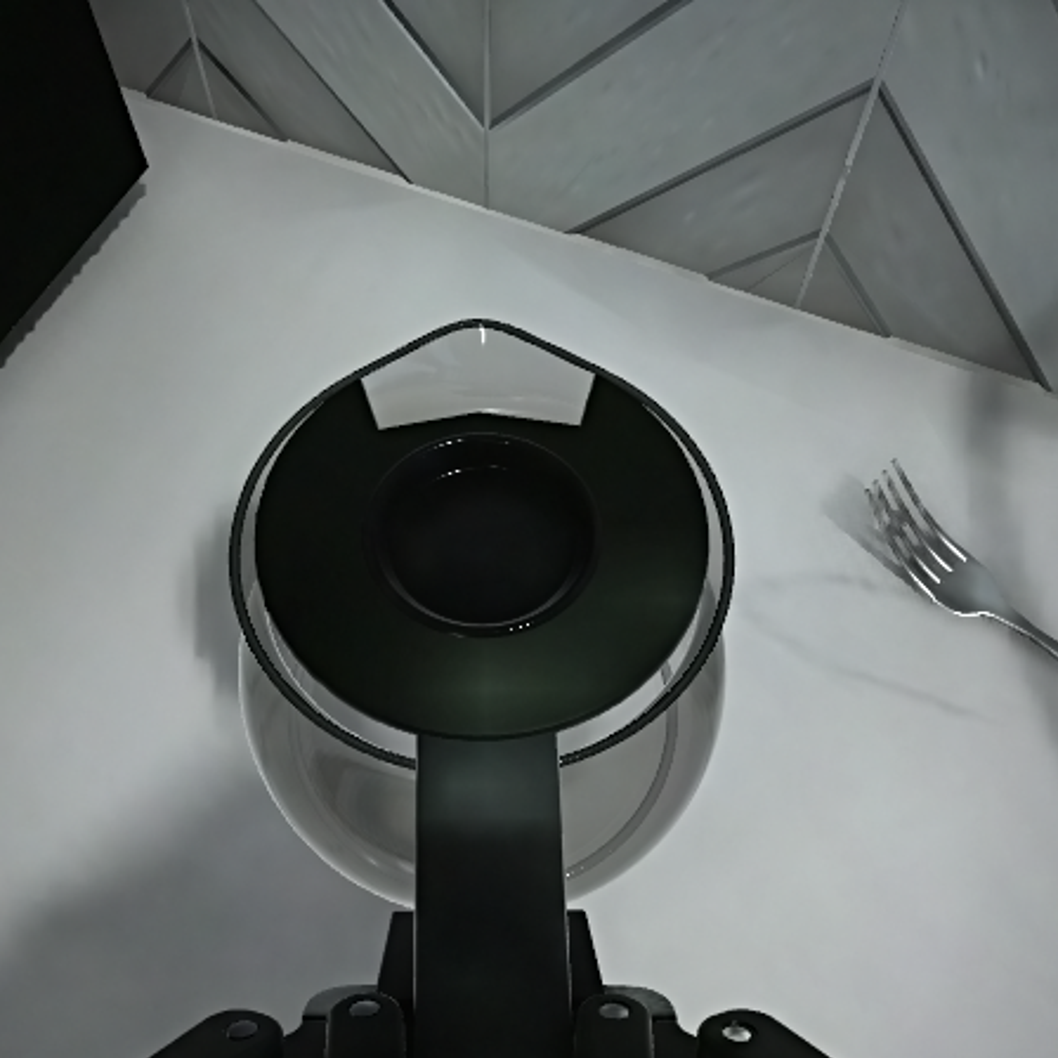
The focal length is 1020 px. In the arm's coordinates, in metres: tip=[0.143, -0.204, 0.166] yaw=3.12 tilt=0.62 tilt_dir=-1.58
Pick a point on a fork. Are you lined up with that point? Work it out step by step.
Fork: at (969, 582)
Spot straight below the gripper: (492, 1019)
Error right in the picture ≈ 0.178 m
Error up in the picture ≈ 0.149 m
Picture right, in the arm's axes = (cos(yaw), sin(yaw)) = (cos(3.12), sin(3.12)) = (-1.000, 0.022)
Picture up, in the arm's axes = (-sin(yaw), cos(yaw)) = (-0.022, -1.000)
Move = error right × picture right + error up × picture up = 0.178 × (-1.000, 0.022) + 0.149 × (-0.022, -1.000) = (-0.181, -0.145) m
Target = tip + move = (0.143, -0.204) + (-0.181, -0.145) = (-0.038, -0.349) m
Length of the move = √((-0.181)² + (-0.145)²) = 0.232 m
Lined up (within 0.02 m)? 0.232 ≥ 0.02, so no
